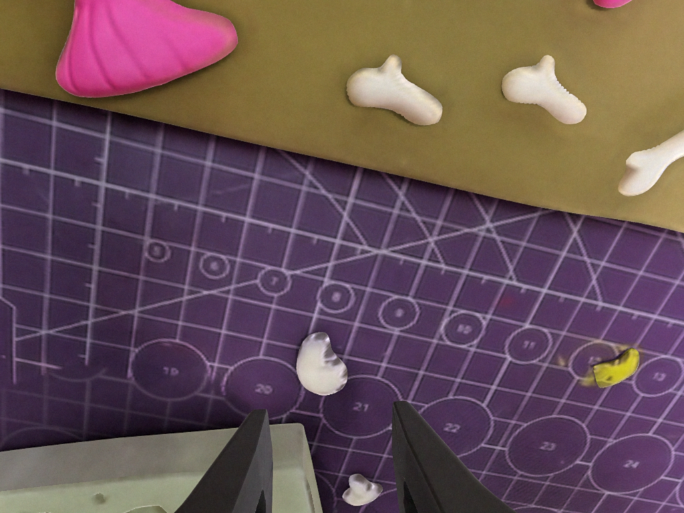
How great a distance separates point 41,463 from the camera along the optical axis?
0.13 m

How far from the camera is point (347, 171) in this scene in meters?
0.11

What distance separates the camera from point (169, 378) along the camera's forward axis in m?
0.13

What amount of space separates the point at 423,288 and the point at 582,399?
2.29 inches

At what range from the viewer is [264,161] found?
10.7 centimetres

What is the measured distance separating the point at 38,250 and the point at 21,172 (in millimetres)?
18

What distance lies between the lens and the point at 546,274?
4.81 inches

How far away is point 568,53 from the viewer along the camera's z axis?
90 mm

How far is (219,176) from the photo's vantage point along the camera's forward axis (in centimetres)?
10.8

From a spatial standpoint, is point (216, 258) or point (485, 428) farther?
point (485, 428)

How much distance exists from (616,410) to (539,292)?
48mm

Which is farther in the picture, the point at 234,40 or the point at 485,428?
the point at 485,428

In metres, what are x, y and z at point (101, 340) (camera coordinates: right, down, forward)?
(-0.058, 0.020, 0.125)

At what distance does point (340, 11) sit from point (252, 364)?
3.29 inches

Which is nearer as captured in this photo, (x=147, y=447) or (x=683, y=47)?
(x=683, y=47)

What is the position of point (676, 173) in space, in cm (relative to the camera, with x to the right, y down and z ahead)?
(6.5, -1.6, 10.2)

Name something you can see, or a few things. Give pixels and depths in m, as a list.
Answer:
- pink dress doll (123, 40): 0.081 m
- small yellow clay scrap (623, 369): 0.134 m
- small pale clay scrap (313, 354): 0.125 m

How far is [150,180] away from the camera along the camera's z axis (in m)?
0.11
